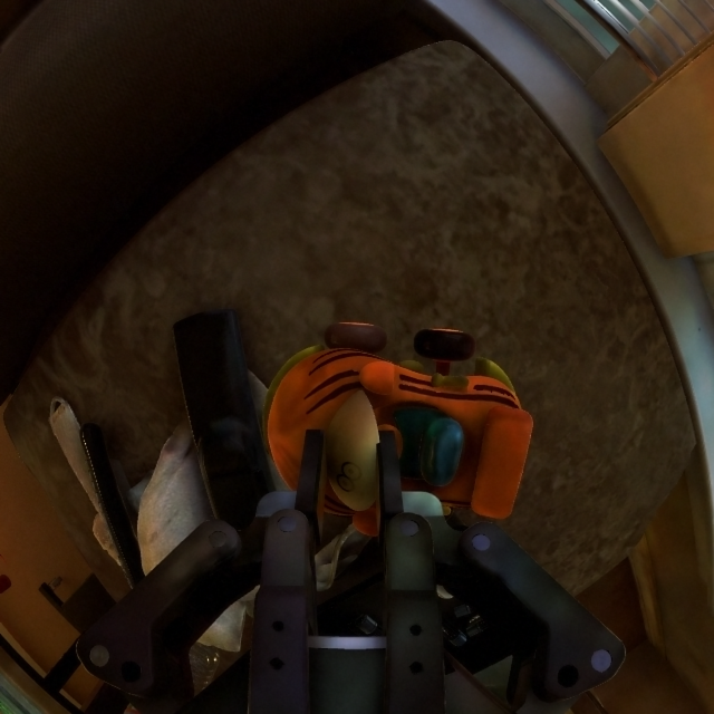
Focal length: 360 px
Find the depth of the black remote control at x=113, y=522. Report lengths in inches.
9.1 in

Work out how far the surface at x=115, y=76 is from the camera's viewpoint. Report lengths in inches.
5.1 in

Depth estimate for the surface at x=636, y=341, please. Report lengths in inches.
9.5 in

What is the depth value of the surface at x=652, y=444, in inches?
9.8 in

